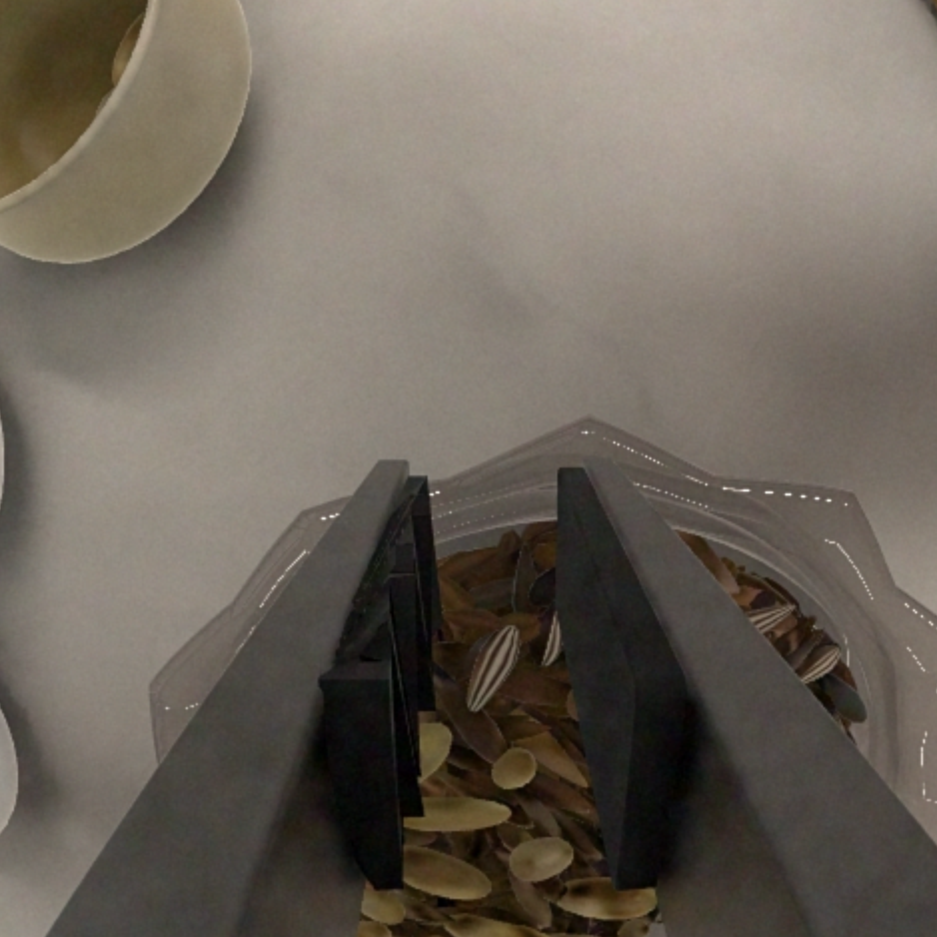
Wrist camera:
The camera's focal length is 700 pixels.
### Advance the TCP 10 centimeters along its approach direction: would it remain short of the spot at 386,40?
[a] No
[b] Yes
[a] No

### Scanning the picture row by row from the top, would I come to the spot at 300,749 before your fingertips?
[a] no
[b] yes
[a] no

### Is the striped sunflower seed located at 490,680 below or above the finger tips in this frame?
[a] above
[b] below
[b] below

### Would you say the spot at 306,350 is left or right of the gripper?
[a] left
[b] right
[a] left

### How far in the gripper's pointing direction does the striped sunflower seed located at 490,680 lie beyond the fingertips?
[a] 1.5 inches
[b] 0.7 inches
[a] 1.5 inches

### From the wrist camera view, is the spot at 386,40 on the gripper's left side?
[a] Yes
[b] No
[a] Yes

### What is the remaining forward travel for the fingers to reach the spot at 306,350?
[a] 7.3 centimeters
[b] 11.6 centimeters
[a] 7.3 centimeters

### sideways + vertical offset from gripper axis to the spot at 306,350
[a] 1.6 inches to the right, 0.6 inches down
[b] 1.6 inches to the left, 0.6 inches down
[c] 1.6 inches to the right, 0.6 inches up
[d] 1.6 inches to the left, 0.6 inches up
[d] 1.6 inches to the left, 0.6 inches up

